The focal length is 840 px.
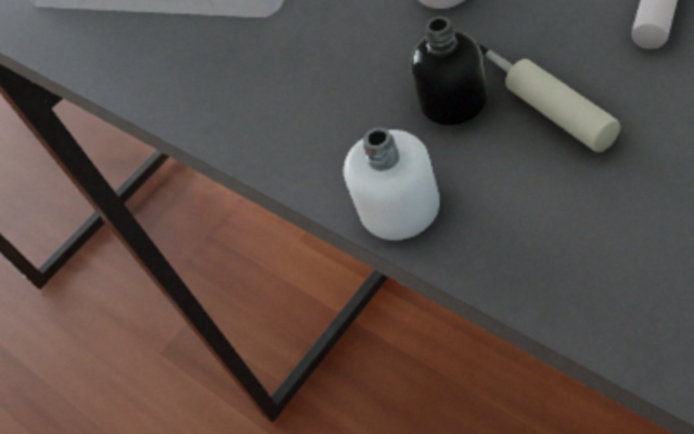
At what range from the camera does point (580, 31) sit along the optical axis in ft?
1.303

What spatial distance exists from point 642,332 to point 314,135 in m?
0.177

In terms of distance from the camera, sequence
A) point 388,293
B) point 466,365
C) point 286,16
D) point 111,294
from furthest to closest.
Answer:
point 111,294, point 388,293, point 466,365, point 286,16

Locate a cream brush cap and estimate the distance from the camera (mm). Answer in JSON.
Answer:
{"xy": [578, 109], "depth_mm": 349}

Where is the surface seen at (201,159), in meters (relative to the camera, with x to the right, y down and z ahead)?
(-0.070, -0.028, 0.408)

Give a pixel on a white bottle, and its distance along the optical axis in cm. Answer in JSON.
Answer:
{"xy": [393, 166], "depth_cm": 33.2}

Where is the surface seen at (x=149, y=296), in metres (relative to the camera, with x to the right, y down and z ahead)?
(-0.302, 0.122, 1.310)

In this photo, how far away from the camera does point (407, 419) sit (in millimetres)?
1090

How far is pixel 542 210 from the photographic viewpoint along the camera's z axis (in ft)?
1.127

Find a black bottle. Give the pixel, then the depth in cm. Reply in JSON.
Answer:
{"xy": [447, 83], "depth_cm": 35.9}

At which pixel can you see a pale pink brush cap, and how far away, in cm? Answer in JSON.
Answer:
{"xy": [642, 35], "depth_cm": 37.4}

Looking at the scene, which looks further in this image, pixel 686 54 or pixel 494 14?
pixel 494 14

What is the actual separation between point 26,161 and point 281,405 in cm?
74.5

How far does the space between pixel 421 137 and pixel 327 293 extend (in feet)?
2.840

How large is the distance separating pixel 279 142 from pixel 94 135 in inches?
48.77

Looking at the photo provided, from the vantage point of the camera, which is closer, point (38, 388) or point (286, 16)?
point (286, 16)

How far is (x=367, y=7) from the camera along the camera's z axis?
0.445 meters

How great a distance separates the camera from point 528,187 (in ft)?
1.154

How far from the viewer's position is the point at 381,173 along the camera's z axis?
331 millimetres

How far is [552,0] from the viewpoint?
41.4cm

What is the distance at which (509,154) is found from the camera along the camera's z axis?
36.4cm
